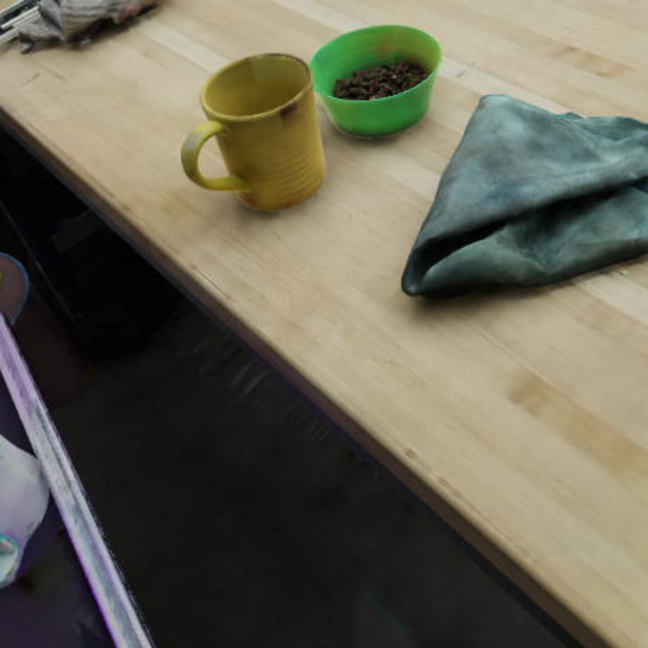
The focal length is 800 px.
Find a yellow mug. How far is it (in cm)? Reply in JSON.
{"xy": [276, 96], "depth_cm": 67.6}
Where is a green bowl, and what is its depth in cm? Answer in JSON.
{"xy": [414, 49], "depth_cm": 73.3}
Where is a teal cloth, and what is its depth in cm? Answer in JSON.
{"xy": [579, 174], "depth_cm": 57.0}
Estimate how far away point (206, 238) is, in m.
0.668
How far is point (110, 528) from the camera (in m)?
1.622
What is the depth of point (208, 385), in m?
1.822
